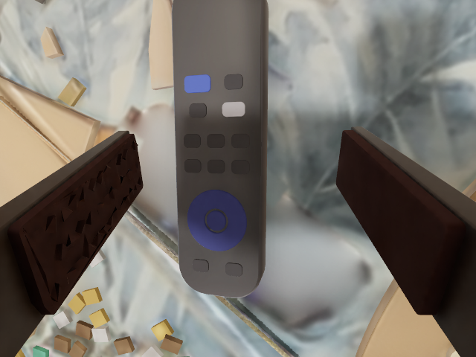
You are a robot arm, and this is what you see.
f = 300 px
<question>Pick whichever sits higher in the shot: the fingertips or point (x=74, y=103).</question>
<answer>Point (x=74, y=103)</answer>
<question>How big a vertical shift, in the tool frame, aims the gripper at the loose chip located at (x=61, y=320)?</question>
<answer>Down: 12.8cm</answer>
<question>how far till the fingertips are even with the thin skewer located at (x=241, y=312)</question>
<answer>1.9cm</answer>
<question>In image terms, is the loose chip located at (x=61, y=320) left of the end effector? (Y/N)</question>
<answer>Y</answer>
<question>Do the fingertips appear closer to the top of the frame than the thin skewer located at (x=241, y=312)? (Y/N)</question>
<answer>Y</answer>
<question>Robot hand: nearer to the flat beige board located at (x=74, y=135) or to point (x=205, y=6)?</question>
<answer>Point (x=205, y=6)</answer>
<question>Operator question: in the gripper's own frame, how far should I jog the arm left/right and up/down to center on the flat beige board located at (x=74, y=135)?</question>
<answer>Left: 9.4cm, down: 1.3cm</answer>
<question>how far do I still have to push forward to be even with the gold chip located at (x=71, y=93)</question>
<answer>7.8cm</answer>
